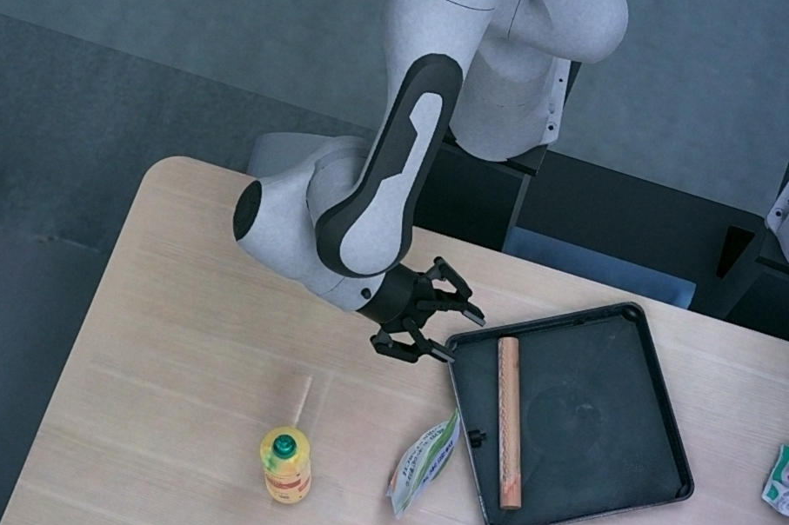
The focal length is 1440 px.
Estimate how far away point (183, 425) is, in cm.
193.3
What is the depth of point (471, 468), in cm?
191.0
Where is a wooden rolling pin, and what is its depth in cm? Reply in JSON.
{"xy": [504, 353], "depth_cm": 194.0}
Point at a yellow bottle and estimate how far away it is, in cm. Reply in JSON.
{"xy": [279, 472], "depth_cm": 171.8}
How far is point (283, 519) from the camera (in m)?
1.890
